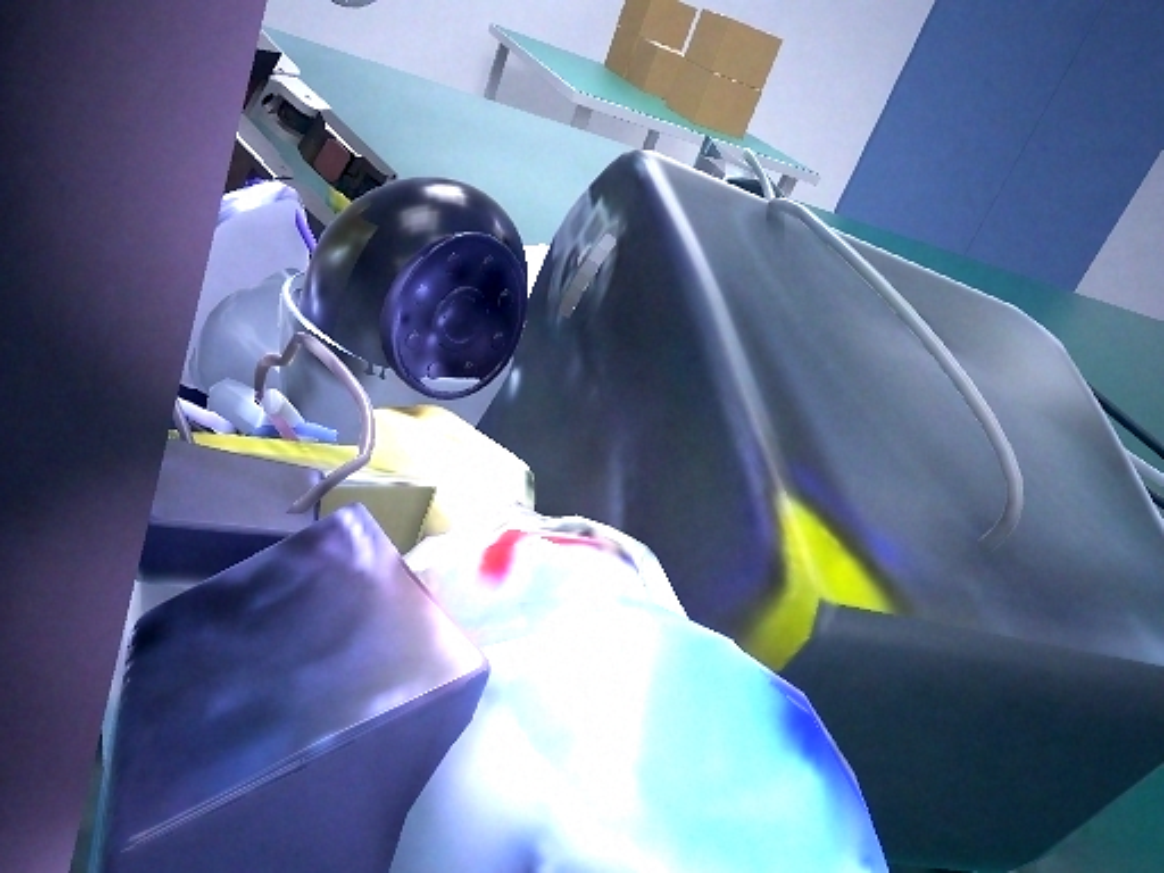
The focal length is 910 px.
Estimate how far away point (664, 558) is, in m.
0.302
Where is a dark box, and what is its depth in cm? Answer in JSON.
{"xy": [371, 694], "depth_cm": 17.9}
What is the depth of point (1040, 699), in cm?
27.9
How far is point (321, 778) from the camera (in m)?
0.169
